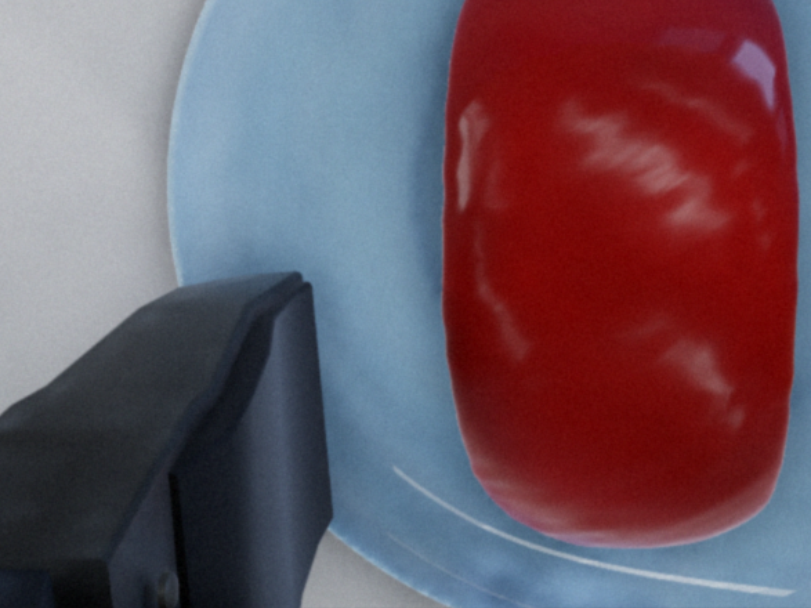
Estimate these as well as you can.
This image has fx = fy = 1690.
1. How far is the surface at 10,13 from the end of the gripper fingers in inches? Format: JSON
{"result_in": 2.8}
